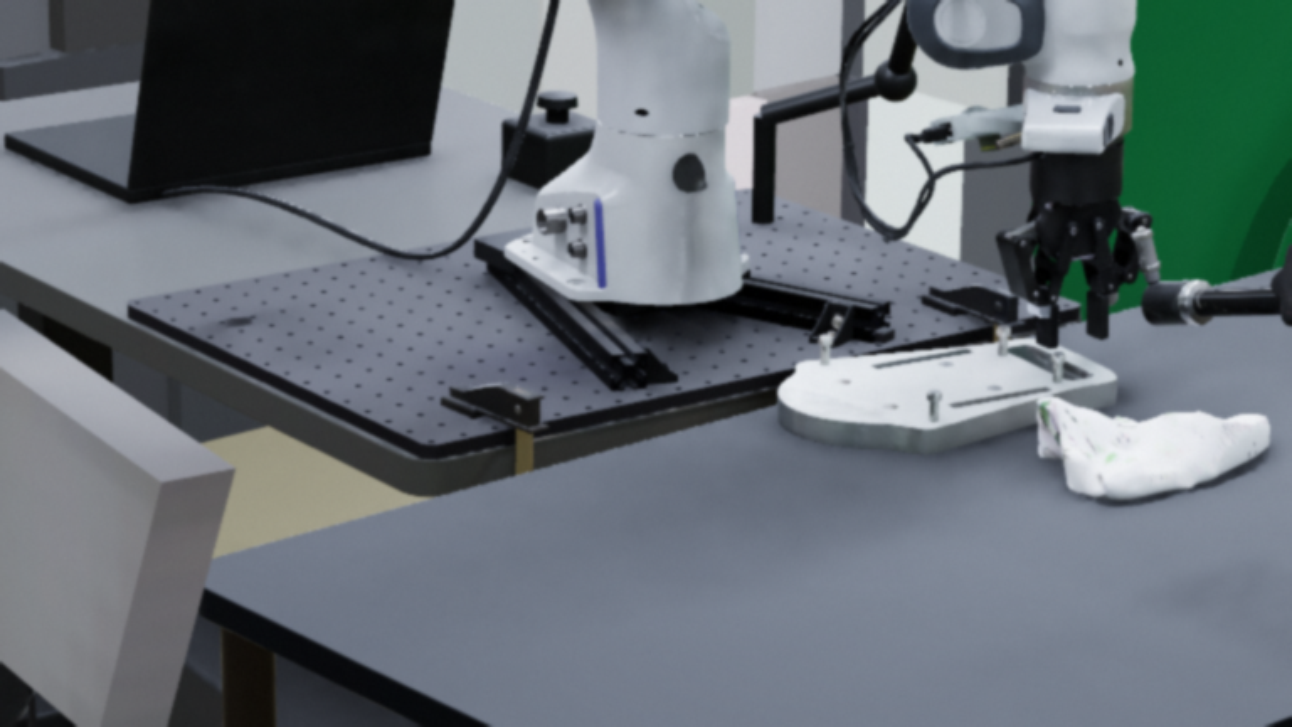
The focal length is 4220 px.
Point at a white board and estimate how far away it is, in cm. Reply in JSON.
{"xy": [890, 397], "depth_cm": 335.0}
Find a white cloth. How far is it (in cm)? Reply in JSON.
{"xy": [1193, 438], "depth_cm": 323.2}
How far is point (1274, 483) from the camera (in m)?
3.233
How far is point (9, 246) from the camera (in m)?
3.817
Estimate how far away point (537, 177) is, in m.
4.021
